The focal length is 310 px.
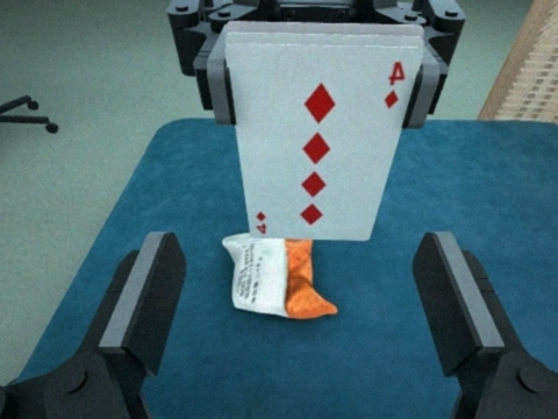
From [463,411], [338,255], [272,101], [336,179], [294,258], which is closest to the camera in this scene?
[463,411]

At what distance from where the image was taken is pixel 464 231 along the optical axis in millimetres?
363

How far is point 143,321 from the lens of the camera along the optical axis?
3.25 inches

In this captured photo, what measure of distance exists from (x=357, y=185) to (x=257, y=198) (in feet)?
0.14

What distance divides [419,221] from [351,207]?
28.1cm

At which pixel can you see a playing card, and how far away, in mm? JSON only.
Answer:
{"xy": [313, 144], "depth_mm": 111}

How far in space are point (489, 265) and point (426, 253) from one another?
297 mm

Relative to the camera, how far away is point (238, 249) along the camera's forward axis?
318 mm

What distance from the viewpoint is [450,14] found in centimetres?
12.0

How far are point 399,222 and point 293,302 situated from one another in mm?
175

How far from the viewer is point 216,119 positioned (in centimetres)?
10.5

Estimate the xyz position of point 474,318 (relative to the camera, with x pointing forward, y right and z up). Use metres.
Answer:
(0.075, 0.049, -0.027)

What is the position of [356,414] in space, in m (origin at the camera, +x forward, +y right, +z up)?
(0.240, 0.060, -0.159)

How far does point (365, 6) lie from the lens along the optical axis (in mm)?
132

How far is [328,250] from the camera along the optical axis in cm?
34.9

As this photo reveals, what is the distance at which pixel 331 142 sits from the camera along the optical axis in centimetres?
11.0

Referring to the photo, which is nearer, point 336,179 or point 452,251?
point 452,251

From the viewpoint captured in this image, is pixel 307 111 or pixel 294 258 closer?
pixel 307 111
